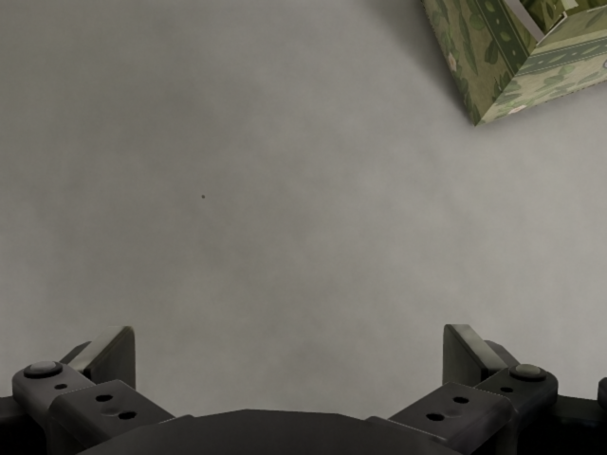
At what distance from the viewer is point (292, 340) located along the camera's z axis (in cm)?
35.0

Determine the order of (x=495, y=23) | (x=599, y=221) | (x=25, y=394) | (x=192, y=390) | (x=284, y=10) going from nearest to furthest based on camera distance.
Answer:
(x=25, y=394), (x=495, y=23), (x=192, y=390), (x=599, y=221), (x=284, y=10)

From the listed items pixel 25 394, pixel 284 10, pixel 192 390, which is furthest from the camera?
pixel 284 10

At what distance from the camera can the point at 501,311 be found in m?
0.355

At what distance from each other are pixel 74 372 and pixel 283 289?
22.7 cm

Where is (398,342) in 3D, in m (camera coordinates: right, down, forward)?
(0.052, 0.062, 0.350)

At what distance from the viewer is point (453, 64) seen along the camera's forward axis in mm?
375

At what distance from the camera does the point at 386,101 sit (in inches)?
14.98

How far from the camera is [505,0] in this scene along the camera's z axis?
0.286 m

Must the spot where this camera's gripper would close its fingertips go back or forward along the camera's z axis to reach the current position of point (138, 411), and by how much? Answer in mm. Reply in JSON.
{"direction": "back", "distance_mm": 88}

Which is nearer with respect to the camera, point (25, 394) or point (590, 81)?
point (25, 394)

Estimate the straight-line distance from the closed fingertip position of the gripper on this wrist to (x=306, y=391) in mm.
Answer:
162

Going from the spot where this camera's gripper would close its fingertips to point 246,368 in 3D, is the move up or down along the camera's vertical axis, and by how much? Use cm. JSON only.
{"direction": "down", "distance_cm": 4.1}

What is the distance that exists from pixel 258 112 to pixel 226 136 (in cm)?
2.4

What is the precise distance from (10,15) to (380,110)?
23.0 cm

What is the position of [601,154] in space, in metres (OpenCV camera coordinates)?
(0.173, -0.043, 0.375)

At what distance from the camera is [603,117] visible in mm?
380

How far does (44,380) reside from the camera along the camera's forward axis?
12.8 cm

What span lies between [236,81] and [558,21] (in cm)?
18.7

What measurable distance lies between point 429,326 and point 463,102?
0.437 ft

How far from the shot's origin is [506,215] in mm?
366

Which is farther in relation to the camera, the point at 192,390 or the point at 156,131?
the point at 156,131

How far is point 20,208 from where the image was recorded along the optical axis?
0.364 m

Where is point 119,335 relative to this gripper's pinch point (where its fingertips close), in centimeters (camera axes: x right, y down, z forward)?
(-4.3, -0.7, -2.6)

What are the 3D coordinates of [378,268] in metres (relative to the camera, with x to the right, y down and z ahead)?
(0.042, 0.023, 0.359)

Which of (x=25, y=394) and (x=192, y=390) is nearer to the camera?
(x=25, y=394)

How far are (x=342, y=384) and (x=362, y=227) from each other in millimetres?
86
